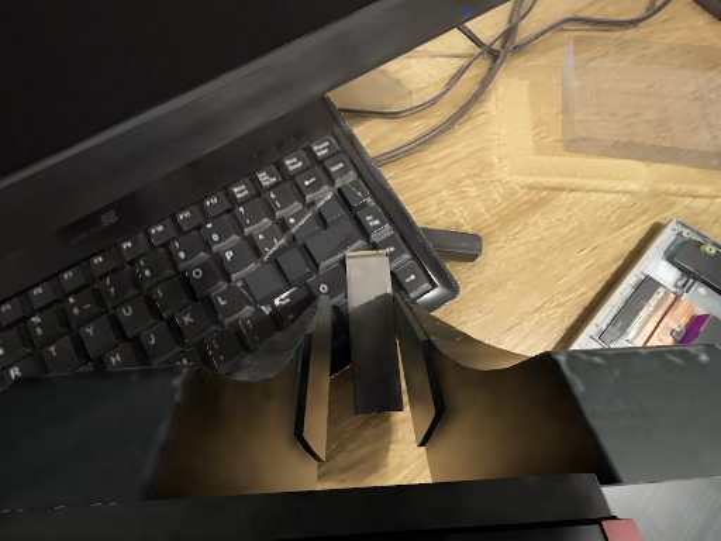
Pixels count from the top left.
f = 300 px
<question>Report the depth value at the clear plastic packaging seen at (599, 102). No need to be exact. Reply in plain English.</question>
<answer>The depth at the clear plastic packaging seen at (599, 102) is 0.22 m.</answer>
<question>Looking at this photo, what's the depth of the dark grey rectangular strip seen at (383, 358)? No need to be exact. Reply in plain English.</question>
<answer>The distance from the camera to the dark grey rectangular strip seen at (383, 358) comes out to 0.15 m.</answer>
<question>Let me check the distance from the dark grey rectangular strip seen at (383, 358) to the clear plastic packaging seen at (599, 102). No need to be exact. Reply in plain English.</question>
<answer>The distance from the dark grey rectangular strip seen at (383, 358) to the clear plastic packaging seen at (599, 102) is 0.24 m.</answer>
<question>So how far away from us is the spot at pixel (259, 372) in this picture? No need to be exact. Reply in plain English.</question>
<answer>The camera is separated from the spot at pixel (259, 372) by 0.07 m.</answer>
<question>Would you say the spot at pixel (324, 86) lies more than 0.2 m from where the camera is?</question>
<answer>no</answer>
